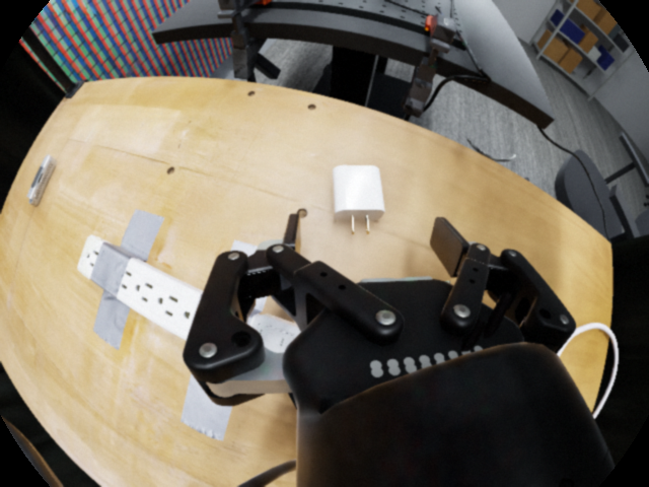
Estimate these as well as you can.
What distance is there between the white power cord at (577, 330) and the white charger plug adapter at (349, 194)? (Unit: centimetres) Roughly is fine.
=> 34 cm
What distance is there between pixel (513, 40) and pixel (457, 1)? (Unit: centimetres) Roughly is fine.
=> 14 cm
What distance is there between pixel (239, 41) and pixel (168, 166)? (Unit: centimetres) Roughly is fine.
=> 18 cm
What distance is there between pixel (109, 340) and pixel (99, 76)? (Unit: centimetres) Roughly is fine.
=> 79 cm
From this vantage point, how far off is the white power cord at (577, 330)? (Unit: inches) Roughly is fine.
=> 8 in
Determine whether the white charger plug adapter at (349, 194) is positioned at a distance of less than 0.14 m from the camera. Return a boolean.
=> false
